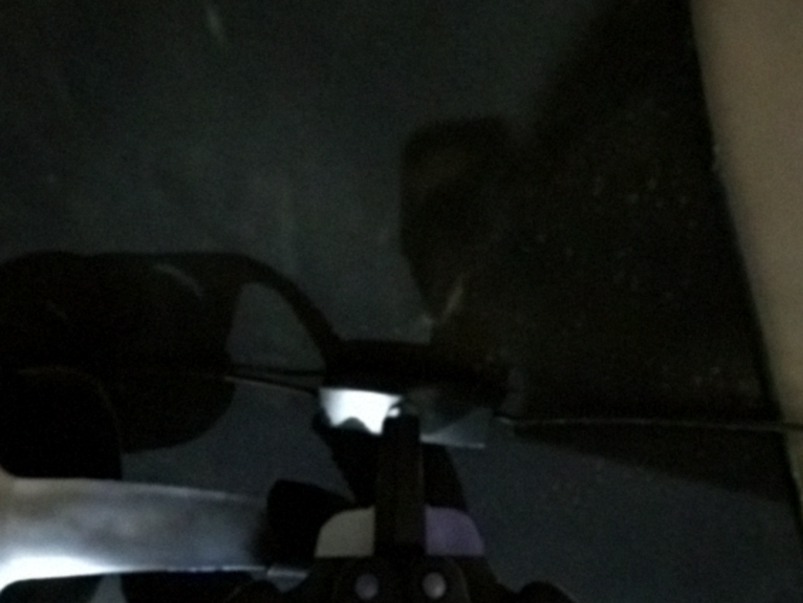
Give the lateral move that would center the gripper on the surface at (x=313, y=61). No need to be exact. 2 cm to the left to line up with the surface at (x=313, y=61).
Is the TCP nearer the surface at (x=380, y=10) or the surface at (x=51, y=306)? The answer is the surface at (x=380, y=10).
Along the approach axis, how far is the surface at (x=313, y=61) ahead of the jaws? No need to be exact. It's 4 cm.
